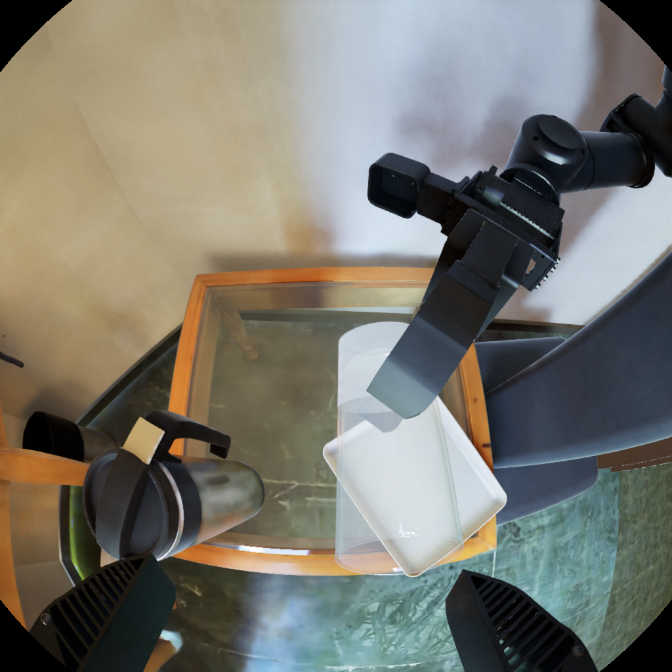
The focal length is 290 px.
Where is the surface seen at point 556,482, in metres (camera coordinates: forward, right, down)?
(0.520, 0.546, 0.361)

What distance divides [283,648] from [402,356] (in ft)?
3.432

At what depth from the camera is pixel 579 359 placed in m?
0.301

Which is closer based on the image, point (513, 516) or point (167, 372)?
point (513, 516)

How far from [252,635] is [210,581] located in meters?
0.225

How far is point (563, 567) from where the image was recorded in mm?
587

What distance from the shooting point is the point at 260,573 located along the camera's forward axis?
2.117 ft

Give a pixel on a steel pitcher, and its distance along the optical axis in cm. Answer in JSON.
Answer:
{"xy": [211, 499], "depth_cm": 23.7}

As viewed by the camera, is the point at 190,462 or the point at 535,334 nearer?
the point at 190,462

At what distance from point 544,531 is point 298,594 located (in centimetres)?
82.3

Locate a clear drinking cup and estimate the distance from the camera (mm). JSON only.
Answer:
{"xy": [412, 516], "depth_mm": 105}

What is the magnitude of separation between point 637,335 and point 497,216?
224 mm

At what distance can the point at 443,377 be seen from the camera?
11.6 cm

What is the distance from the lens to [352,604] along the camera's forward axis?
0.604 metres

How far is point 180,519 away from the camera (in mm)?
173

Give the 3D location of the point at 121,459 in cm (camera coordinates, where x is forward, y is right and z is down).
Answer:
(17.1, -16.5, 9.5)

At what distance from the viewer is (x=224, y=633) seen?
533mm

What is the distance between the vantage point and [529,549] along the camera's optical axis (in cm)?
64.2

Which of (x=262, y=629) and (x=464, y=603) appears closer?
(x=464, y=603)
